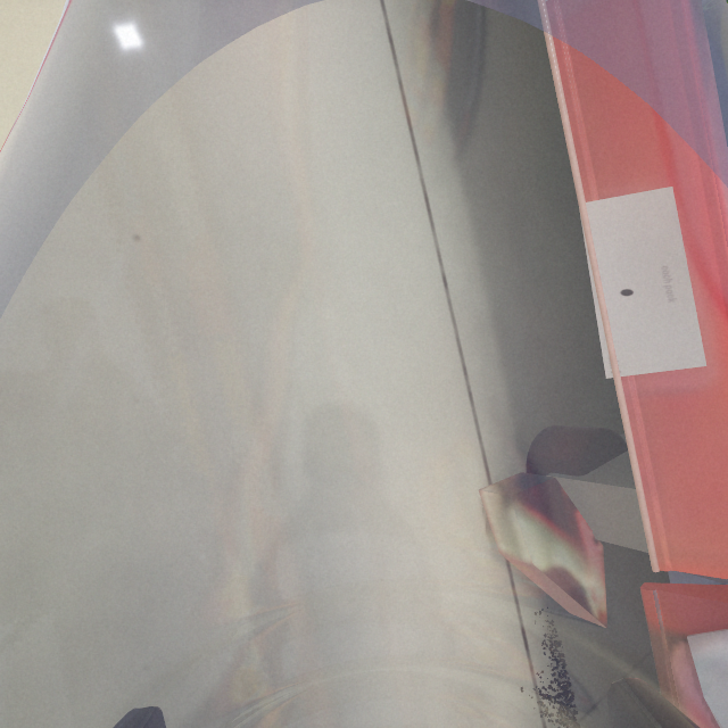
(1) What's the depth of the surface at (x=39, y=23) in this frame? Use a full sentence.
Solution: Looking through the camera, the surface at (x=39, y=23) is about 17 cm away.
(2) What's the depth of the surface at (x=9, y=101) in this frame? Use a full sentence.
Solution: Looking through the camera, the surface at (x=9, y=101) is about 16 cm away.
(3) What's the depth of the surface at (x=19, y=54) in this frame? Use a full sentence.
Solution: Looking through the camera, the surface at (x=19, y=54) is about 16 cm away.
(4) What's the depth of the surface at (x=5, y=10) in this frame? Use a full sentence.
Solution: Looking through the camera, the surface at (x=5, y=10) is about 16 cm away.
